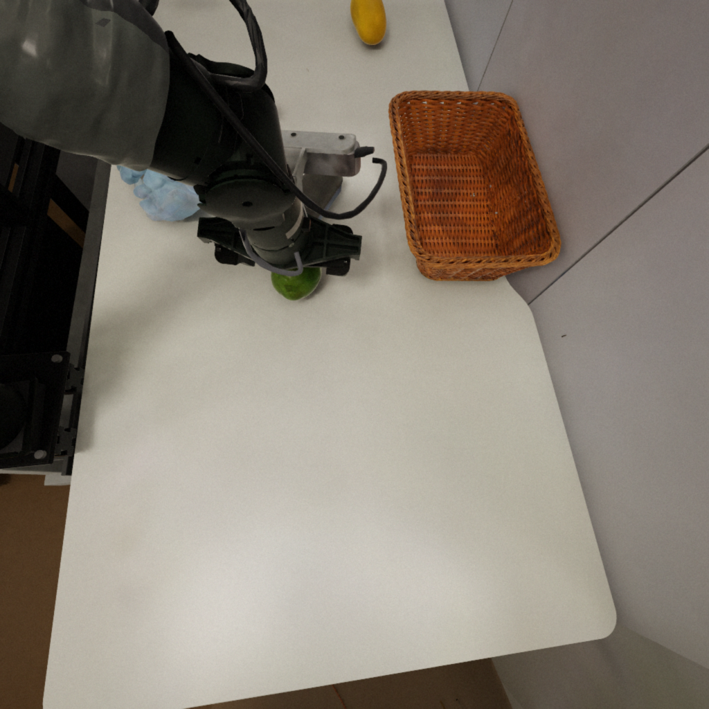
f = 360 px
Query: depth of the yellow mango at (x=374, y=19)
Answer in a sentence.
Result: Along the camera's viewing axis, the yellow mango at (x=374, y=19) is 633 millimeters out.
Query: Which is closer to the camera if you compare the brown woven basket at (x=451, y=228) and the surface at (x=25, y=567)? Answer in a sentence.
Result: Looking at the brown woven basket at (x=451, y=228) and the surface at (x=25, y=567), the camera sits closer to the brown woven basket at (x=451, y=228).
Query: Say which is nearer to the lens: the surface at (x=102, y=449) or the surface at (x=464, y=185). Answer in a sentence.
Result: Weighing the surface at (x=102, y=449) against the surface at (x=464, y=185) for camera distance, the nearer is the surface at (x=102, y=449).
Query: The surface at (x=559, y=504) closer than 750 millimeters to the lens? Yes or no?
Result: Yes.
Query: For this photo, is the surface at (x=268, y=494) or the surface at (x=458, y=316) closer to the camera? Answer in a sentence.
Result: Measured from the camera, the closer of the surface at (x=268, y=494) and the surface at (x=458, y=316) is the surface at (x=268, y=494).
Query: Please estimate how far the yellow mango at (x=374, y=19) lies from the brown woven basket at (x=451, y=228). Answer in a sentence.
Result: Measured point to point, the yellow mango at (x=374, y=19) and the brown woven basket at (x=451, y=228) are 422 millimeters apart.
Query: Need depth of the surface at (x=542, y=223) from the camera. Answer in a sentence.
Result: Looking through the camera, the surface at (x=542, y=223) is about 471 millimeters away.
